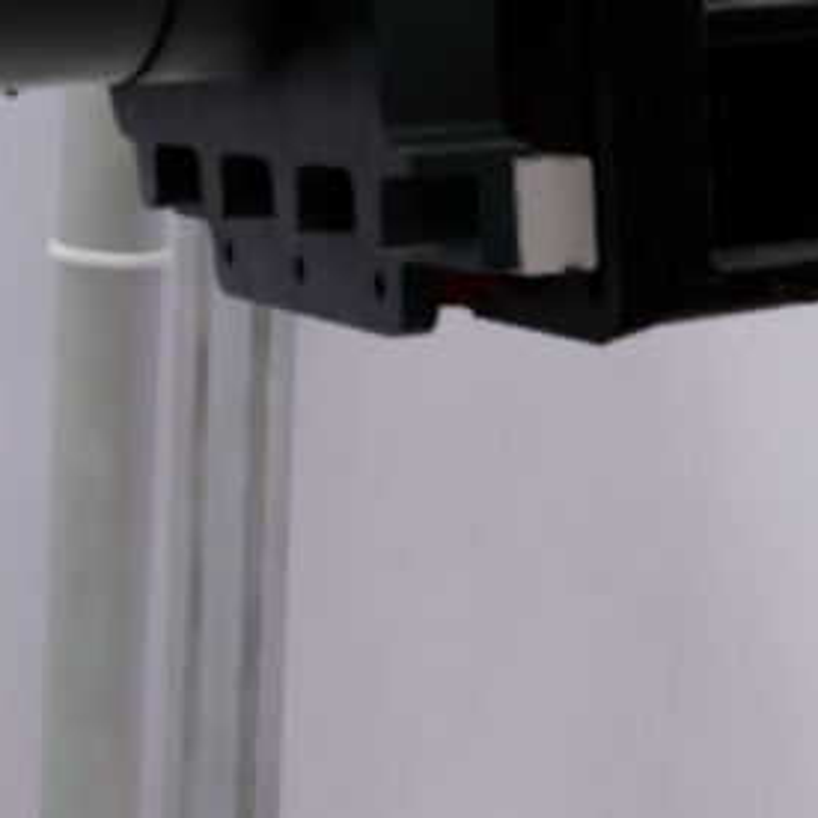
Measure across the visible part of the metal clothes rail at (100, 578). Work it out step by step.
Actual size ≈ 2.2 cm
Edges: (45, 577), (151, 580)
Size in pixels = √((151 − 45)² + (580 − 577)²) = 106 px
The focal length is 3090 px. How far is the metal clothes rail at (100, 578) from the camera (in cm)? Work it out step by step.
Distance from the camera = focal length × actual size / size in pixels = 3090 × 2.2 / 106 = 64.1 cm
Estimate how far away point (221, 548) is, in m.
1.066
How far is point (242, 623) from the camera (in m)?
1.089
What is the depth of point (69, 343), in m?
0.656
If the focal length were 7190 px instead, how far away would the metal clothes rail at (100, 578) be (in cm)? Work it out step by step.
Distance from the camera = focal length × actual size / size in pixels = 7190 × 2.2 / 106 = 149.2 cm
